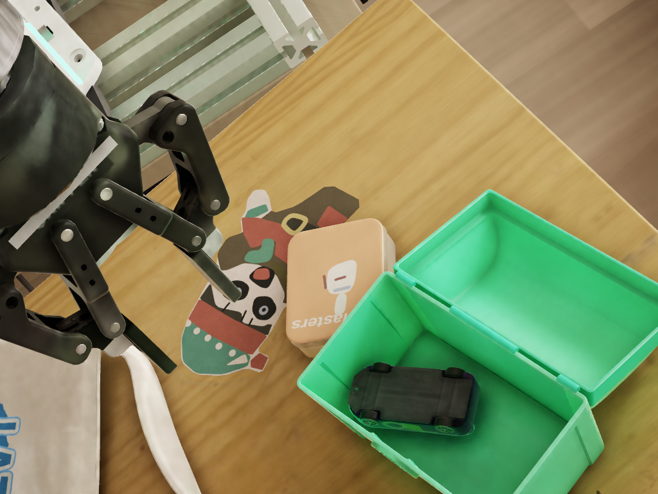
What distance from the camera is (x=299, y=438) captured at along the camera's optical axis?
2.854 feet

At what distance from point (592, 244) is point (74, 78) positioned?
56.1 cm

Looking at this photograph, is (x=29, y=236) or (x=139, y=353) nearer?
(x=29, y=236)

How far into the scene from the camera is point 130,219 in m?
0.709

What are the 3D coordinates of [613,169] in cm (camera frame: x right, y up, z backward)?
(36.3, 9.8, -200.0)

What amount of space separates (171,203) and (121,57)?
0.361 m

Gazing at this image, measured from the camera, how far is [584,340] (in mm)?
822

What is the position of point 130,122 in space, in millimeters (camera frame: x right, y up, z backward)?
(-90, 56, -712)

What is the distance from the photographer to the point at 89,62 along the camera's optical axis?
129.1 centimetres

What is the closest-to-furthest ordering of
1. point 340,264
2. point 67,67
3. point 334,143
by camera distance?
point 340,264 → point 334,143 → point 67,67

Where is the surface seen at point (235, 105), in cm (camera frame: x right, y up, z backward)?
(-7.7, 11.6, -129.2)

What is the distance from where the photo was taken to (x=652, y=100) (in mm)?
2027

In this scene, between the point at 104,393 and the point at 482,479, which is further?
the point at 104,393

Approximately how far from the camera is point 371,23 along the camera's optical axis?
3.252ft

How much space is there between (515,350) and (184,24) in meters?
0.617

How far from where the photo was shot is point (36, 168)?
25.71 inches

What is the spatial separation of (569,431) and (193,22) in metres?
0.659

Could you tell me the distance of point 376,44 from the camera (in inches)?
38.64

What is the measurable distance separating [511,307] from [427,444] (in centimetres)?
8.6

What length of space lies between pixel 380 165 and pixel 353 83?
2.63 inches

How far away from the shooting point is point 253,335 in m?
0.914

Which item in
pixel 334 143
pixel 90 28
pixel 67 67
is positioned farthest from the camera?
pixel 90 28

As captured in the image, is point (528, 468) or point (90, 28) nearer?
point (528, 468)
